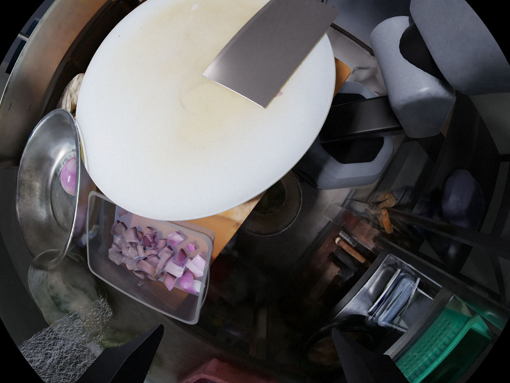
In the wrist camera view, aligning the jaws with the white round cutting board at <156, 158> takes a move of 117 mm left and 107 mm up.
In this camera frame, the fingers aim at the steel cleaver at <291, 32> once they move up.
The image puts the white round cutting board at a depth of 217 mm.
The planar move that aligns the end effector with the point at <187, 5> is 104 mm left and 367 mm up.
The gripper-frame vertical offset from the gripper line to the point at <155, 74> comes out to 226 mm up.
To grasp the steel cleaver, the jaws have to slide right.
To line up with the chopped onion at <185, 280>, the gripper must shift left.
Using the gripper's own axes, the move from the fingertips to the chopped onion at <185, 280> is 122 mm left, 99 mm down and 225 mm forward.
